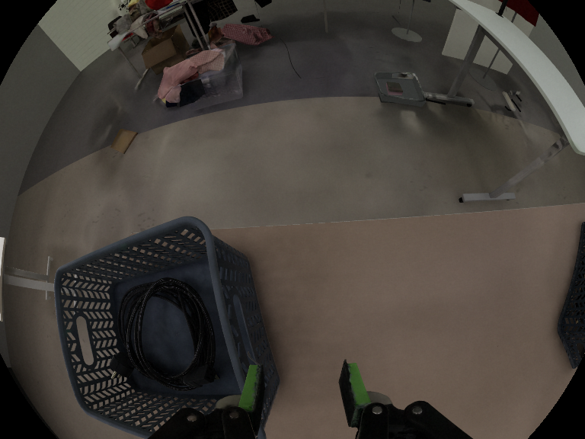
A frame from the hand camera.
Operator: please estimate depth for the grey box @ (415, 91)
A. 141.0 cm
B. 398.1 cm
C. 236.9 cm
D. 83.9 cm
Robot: A
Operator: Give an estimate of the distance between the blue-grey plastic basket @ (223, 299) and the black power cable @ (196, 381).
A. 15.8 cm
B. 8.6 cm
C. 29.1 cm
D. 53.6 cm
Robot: A
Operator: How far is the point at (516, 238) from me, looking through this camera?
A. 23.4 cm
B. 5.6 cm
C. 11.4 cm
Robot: A
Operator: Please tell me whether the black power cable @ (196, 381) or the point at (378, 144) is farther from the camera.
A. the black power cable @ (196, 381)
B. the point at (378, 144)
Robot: B
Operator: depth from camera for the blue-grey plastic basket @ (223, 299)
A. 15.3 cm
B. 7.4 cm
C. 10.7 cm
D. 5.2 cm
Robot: A
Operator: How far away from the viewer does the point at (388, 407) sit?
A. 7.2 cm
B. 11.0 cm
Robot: A
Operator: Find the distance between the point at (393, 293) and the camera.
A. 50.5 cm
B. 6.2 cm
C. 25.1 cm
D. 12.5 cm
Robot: C
